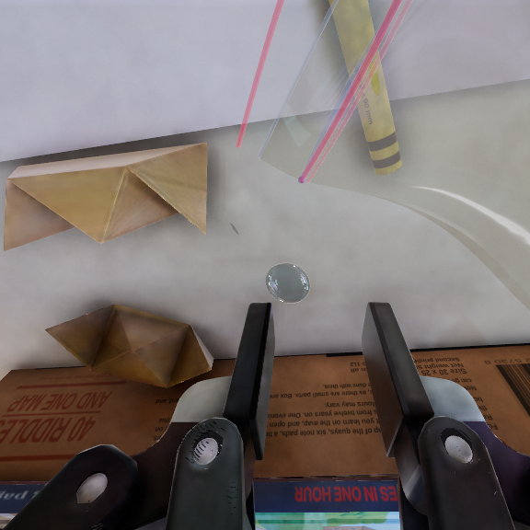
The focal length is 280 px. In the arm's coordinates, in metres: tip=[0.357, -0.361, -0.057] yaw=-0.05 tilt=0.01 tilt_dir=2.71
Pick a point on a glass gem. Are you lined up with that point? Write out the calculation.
Glass gem: at (291, 275)
Where the gripper would land: (316, 279)
Offset right in the picture ~ -0.010 m
Offset up in the picture ~ 0.008 m
Picture right, in the arm's axes = (cos(yaw), sin(yaw)) = (cos(-0.05), sin(-0.05)) = (0.999, -0.050)
Picture up, in the arm's axes = (-sin(yaw), cos(yaw)) = (0.050, 0.999)
Move = offset right * picture right + offset up * picture up = -0.010 * (0.999, -0.050) + 0.008 * (0.050, 0.999) = (-0.010, 0.008) m
New position = tip + move = (0.357, -0.361) + (-0.010, 0.008) = (0.347, -0.353) m
Distance to move = sqrt((-0.010)**2 + 0.008**2) = 0.013 m
Lined up (within 0.02 m)? 0.013 < 0.02, so yes
